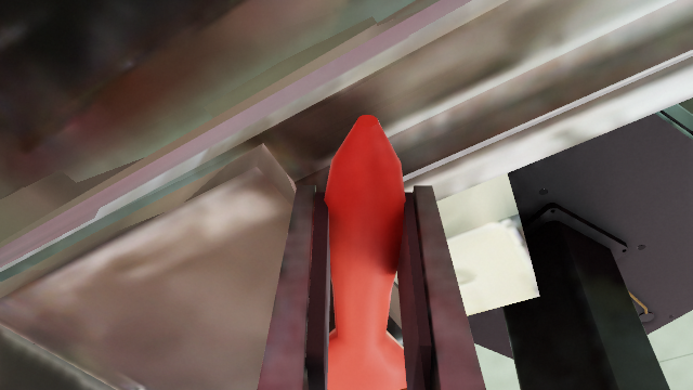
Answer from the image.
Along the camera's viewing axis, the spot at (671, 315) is 1019 mm out.
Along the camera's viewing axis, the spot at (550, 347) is 740 mm out.
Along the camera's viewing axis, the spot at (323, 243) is 111 mm out.
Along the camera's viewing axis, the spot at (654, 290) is 972 mm out.
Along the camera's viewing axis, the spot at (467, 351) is 93 mm out.
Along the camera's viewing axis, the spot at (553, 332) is 746 mm out.
